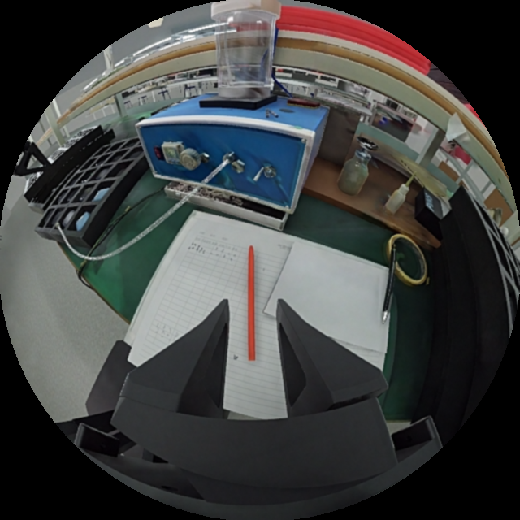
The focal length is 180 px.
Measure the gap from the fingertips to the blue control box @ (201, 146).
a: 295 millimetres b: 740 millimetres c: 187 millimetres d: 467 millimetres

c

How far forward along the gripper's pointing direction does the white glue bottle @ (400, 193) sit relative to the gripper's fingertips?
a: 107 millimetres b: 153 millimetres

b

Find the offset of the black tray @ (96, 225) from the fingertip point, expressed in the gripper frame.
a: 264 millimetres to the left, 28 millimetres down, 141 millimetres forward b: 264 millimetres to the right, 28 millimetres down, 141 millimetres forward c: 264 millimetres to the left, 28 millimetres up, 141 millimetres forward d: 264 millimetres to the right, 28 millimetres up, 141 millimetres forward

c

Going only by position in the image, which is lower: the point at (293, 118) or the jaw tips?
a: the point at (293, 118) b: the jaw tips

b

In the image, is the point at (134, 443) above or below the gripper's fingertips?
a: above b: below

b

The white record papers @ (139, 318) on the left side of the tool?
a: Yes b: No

a

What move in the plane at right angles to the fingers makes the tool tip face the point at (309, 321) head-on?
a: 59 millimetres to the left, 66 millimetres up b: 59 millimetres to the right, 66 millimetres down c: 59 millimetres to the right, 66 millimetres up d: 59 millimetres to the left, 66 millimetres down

b

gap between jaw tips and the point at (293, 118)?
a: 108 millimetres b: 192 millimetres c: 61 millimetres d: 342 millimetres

b

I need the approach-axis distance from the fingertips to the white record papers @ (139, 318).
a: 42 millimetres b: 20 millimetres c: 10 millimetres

a

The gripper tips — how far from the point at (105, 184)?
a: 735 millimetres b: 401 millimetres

b

